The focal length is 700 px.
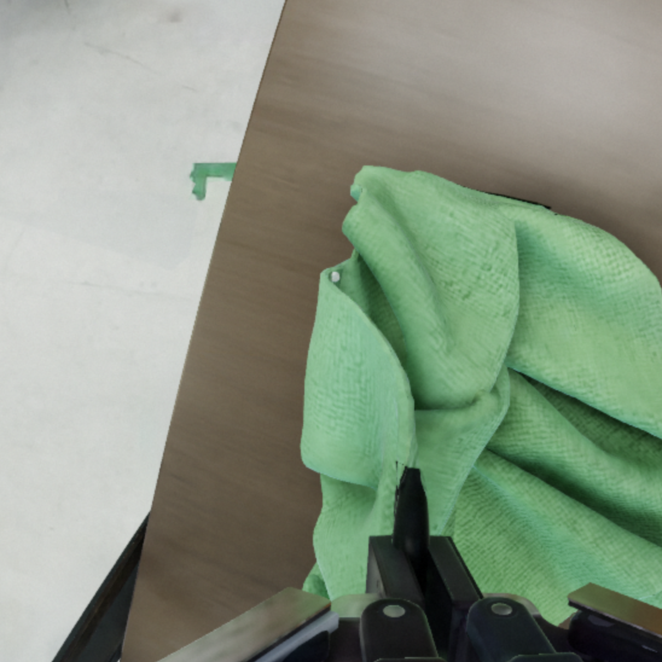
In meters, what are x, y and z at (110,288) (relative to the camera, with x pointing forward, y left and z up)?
(1.125, 0.359, 0.079)

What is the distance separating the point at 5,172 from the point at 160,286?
15.00 inches

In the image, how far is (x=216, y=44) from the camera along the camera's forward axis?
3.331 ft

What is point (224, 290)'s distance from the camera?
30.0 cm

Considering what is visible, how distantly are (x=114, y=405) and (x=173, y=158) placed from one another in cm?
42.6

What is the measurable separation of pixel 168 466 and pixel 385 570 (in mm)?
200

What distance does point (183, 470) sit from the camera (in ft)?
1.043

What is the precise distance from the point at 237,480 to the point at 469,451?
12.4 cm

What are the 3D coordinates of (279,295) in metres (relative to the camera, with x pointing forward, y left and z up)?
(0.293, 0.021, 0.015)

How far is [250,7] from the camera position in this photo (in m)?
0.993

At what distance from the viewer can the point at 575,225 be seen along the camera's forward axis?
0.238m

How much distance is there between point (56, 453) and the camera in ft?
3.966

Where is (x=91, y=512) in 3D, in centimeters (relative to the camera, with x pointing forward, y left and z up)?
(120.7, 44.2, -32.4)

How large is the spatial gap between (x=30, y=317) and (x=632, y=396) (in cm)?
114.4

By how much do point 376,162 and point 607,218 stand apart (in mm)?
90

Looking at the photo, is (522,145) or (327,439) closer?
(327,439)

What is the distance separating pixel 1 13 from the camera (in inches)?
43.67

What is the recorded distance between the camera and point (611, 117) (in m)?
0.246

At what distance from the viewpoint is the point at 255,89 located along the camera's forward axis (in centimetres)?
101.0
